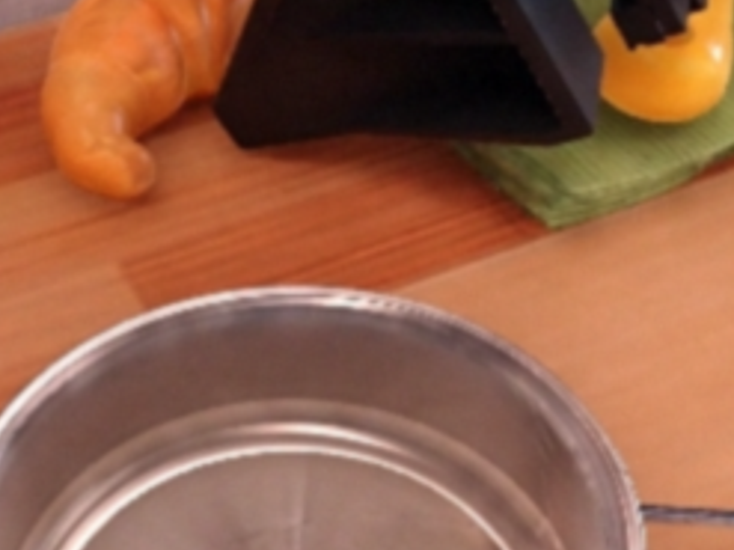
the orange croissant at x=164, y=13 depth (centimeters) = 34.8
the surface at x=57, y=518 depth (centimeters) = 27.7
the surface at x=361, y=343 depth (centimeters) = 28.2
the surface at x=634, y=200 depth (centimeters) = 34.2
the surface at x=340, y=453 depth (centimeters) = 29.2
the surface at x=432, y=489 depth (centimeters) = 28.8
depth at the surface at x=203, y=524 (centimeters) = 28.1
the surface at x=465, y=55 depth from viewpoint (centimeters) = 31.3
